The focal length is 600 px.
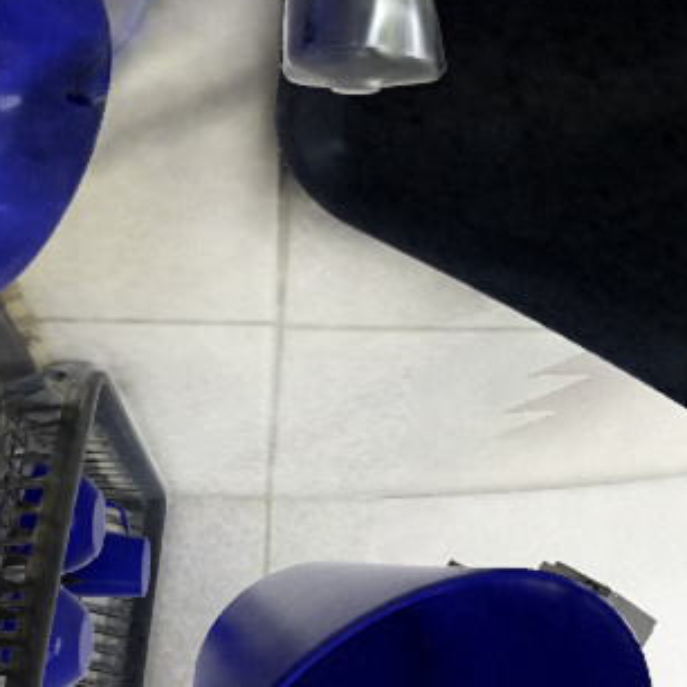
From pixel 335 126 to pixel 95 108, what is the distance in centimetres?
11.0

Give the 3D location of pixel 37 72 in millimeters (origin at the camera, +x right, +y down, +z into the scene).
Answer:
(-104, -96, 174)

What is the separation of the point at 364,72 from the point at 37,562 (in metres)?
0.342

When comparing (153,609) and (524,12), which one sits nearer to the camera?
(524,12)

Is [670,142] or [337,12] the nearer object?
[337,12]

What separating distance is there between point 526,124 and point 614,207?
0.165 feet

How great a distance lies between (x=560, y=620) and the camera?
9.9 cm

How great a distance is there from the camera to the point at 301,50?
0.414 feet

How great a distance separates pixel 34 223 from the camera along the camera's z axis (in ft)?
0.610

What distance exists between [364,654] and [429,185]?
193 millimetres

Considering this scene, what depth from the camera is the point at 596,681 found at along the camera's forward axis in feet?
0.316

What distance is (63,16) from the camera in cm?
15.7

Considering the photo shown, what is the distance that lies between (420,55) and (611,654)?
0.135 metres

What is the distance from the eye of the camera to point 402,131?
24.6cm

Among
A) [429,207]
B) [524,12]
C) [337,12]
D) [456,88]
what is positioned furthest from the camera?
[429,207]

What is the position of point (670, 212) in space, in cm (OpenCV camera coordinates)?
(13.5, -4.9, 21.7)

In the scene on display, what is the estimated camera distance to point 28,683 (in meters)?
0.278

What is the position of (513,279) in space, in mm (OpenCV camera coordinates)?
(78, -28, 267)

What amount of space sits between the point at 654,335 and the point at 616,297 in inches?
1.07

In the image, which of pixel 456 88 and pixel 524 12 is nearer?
pixel 524 12

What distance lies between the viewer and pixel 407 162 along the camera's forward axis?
257 millimetres

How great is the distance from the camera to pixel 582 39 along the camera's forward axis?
0.601 ft

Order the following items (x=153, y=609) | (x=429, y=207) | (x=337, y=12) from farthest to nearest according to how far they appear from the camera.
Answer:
(x=153, y=609) > (x=429, y=207) > (x=337, y=12)
